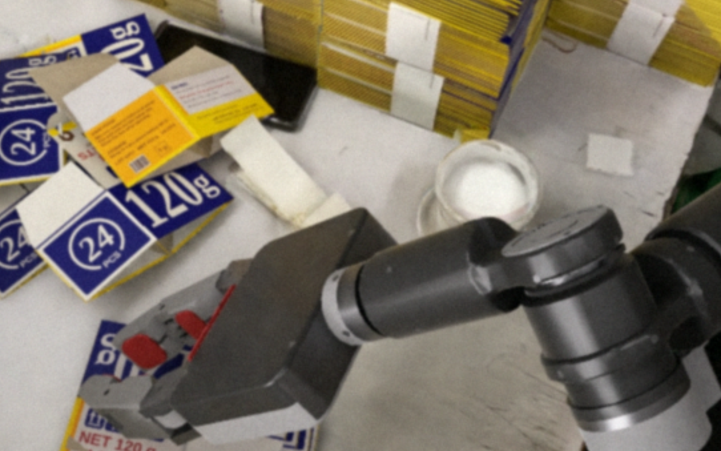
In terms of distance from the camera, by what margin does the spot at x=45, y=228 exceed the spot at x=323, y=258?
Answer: 24.5 cm
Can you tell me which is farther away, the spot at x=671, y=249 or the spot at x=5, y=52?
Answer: The spot at x=5, y=52
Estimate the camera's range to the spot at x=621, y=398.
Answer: 48.6 cm
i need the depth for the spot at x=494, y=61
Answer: 87.5 cm
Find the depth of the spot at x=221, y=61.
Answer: 100.6 cm
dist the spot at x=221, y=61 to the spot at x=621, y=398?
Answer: 63.0 cm
